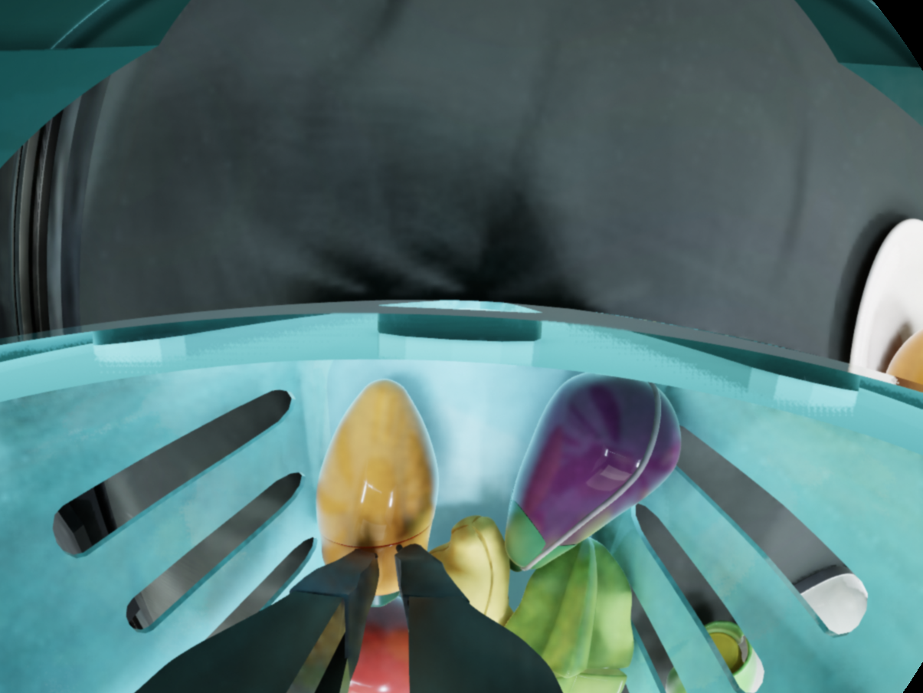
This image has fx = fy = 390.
Q1. Measure how far pixel <195, 81> sits above or below the gripper's centerline in the wrist view.
A1. Roughly 14.8 cm up.

Q2. In the left-right direction, how far is pixel <195, 81> from the fingers?
A2. Maybe 7.5 cm to the left.

Q3. left shift needed to align gripper with pixel <87, 524>? Write 1 for yes and 0 for no.
A3. 1

Q4. Report the distance pixel <195, 81> lies ahead of the fingertips along the gripper's heading.
A4. Around 4.9 cm forward.

Q5. Robot, how far forward along the approach axis is pixel <87, 524> from your fingertips?
A5. 4.1 cm ahead.

